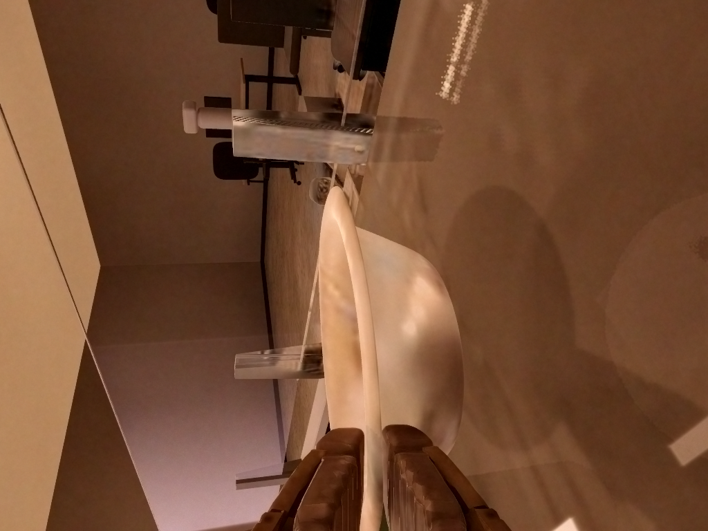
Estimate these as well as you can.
The camera is separated from point 387,399 by 16 centimeters.
The camera is separated from point 301,529 by 10 centimeters.
The camera is separated from point 273,529 by 11 centimeters.
The camera is separated from point 393,256 by 19 centimeters.
The camera is separated from point 325,278 by 27 centimeters.
The camera is separated from point 320,454 by 13 centimeters.
Seen from the camera, point 370,110 lies at a depth of 187 centimeters.
Taking depth into account, point 387,399 and point 325,278 are 12 centimeters apart.
